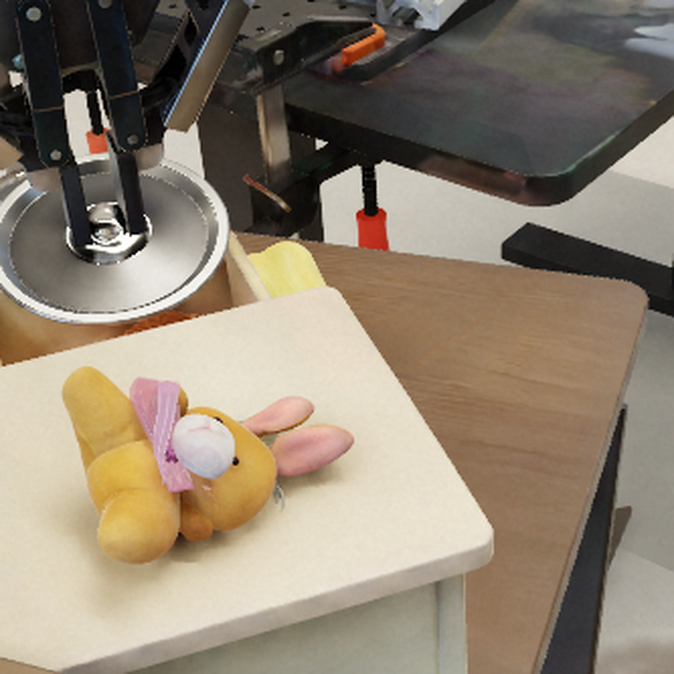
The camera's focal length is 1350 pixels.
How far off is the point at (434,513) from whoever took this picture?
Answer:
394 millimeters.
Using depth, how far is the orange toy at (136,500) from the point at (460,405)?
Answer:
267 millimeters.
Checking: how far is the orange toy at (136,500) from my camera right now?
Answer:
370 millimeters.
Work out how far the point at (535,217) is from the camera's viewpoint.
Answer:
2118 millimeters.
